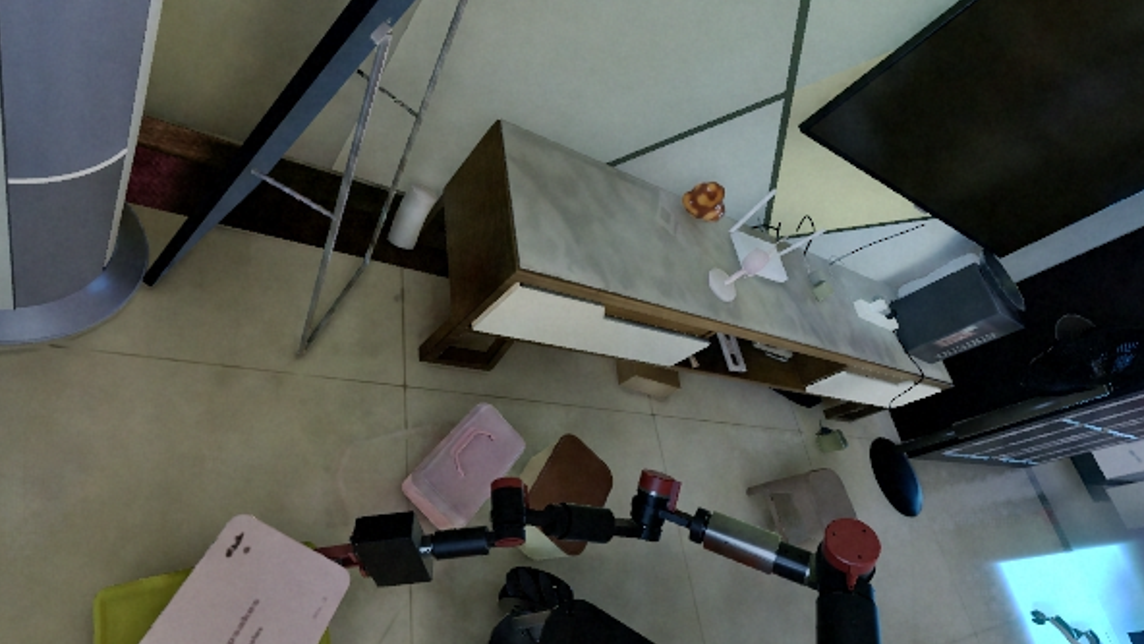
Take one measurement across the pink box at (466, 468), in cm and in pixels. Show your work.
Actual size ≈ 26.1 cm
Edge pixels: (424, 514), (509, 423)
Apparent size = √((509 - 424)² + (514 - 423)²) = 125 px
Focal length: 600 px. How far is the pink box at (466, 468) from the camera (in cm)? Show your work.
Depth = focal length × actual size / apparent size = 600 × 26.1 / 125 = 125.3 cm
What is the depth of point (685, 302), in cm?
141.0
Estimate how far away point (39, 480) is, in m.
0.915
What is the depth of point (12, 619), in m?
0.833
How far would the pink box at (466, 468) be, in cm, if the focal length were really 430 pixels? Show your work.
Depth = focal length × actual size / apparent size = 430 × 26.1 / 125 = 89.8 cm
